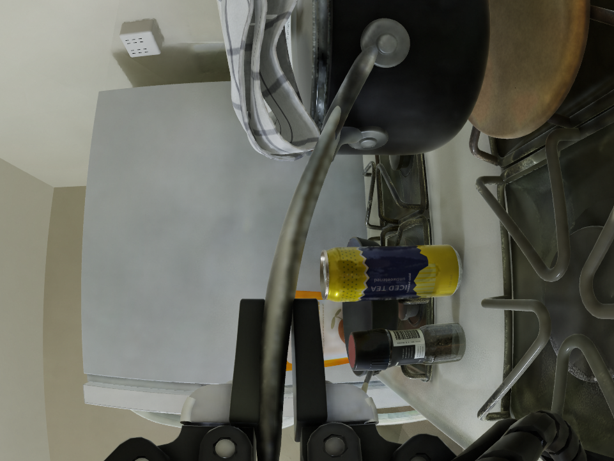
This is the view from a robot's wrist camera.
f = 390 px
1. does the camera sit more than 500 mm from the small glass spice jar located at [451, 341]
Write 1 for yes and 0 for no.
0
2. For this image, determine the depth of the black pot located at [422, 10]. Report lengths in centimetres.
14.9
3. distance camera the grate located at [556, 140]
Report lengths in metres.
0.198
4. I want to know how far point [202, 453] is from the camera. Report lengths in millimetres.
72
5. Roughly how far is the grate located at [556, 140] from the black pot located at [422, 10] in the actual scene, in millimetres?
120
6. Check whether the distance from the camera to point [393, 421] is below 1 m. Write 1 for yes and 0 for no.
1
